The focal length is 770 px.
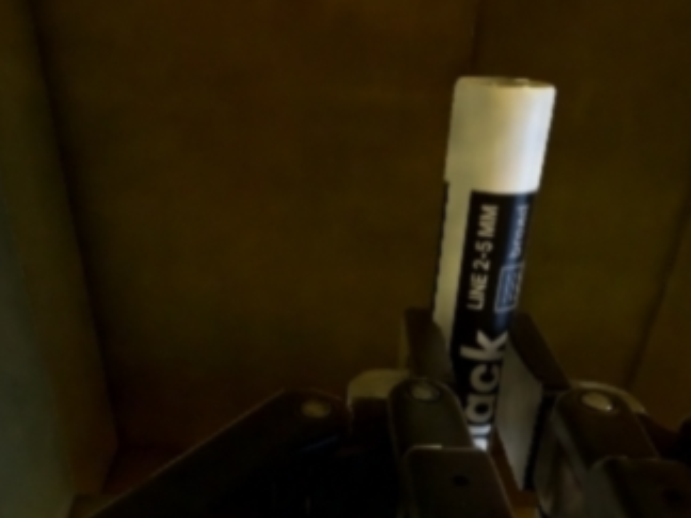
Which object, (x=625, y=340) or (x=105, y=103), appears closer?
(x=105, y=103)

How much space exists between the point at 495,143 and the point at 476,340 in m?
0.039

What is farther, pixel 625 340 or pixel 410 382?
pixel 625 340

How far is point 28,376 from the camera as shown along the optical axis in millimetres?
275

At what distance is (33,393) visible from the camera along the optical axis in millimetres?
279

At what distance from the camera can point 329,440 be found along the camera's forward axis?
4.45 inches

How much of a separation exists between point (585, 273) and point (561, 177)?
52 millimetres

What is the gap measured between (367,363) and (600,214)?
131 millimetres

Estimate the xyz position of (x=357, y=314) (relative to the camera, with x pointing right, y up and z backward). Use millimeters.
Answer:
(5, -27, -374)

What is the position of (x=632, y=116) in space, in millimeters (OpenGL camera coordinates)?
(117, 58, -328)

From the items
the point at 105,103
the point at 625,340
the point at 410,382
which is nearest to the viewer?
the point at 410,382

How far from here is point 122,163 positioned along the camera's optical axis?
1.094 feet

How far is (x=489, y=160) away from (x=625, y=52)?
201mm

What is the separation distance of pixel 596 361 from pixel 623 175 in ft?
0.336

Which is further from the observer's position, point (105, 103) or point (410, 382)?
point (105, 103)

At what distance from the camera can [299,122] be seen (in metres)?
0.325

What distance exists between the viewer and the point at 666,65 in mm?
317

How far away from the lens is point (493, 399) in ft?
0.527

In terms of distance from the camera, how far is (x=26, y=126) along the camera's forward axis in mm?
298

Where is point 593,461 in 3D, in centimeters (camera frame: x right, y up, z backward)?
(3.5, -2.9, -10.9)

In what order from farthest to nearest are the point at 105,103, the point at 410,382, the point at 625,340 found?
1. the point at 625,340
2. the point at 105,103
3. the point at 410,382

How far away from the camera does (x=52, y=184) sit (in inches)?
12.77

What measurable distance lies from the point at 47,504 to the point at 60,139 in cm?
15.2
